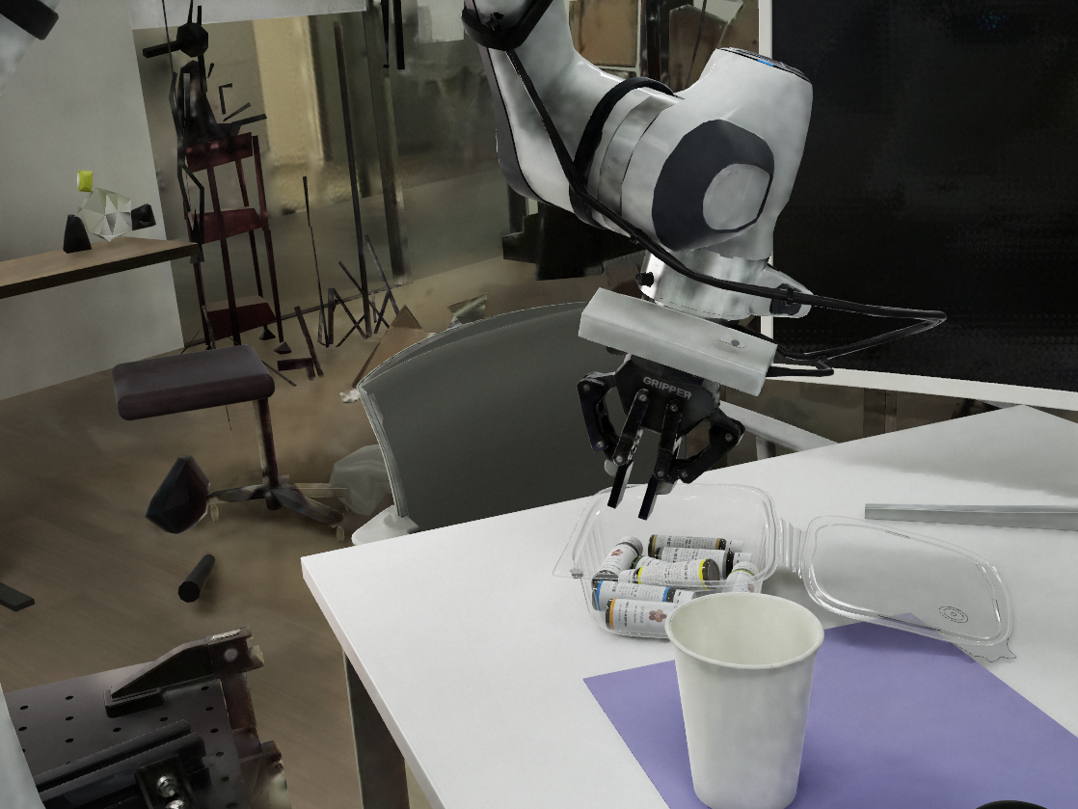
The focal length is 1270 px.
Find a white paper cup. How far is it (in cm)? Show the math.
Location: (768, 666)
Edge pixels: (683, 714), (810, 691)
Apparent size = √((810 − 683)² + (714 − 691)²) = 129 px
Physical size ≈ 7.3 cm
Depth = focal length × physical size ÷ apparent size = 1270 × 7.3 ÷ 129 = 71.9 cm
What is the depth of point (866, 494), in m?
1.174
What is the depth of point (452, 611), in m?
1.019
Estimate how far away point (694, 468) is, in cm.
98.2
